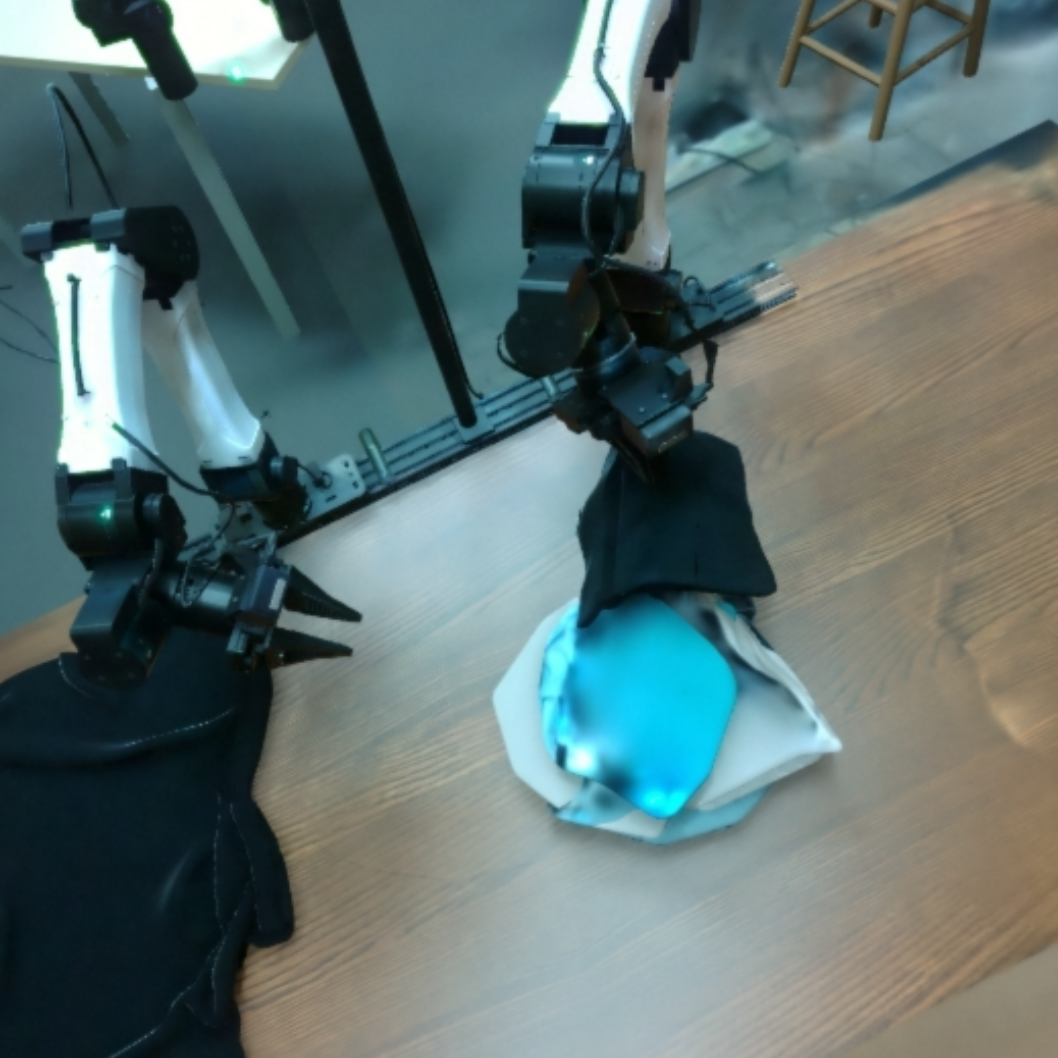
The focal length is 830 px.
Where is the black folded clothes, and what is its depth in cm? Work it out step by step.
Location: (704, 478)
Opposite edges: (579, 539), (751, 509)
Apparent size = √((751 − 579)² + (539 − 509)²) = 175 px
Actual size ≈ 16.0 cm
Depth = focal length × actual size / apparent size = 830 × 16.0 / 175 = 75.9 cm
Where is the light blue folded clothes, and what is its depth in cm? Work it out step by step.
Location: (675, 688)
Opposite edges: (544, 649), (721, 742)
Apparent size = √((721 − 544)² + (742 − 649)²) = 200 px
Actual size ≈ 19.2 cm
Depth = focal length × actual size / apparent size = 830 × 19.2 / 200 = 79.7 cm
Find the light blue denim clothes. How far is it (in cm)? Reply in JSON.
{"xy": [673, 830], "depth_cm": 76.7}
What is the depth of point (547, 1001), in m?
0.774
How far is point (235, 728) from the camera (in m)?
0.946
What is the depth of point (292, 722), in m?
0.945
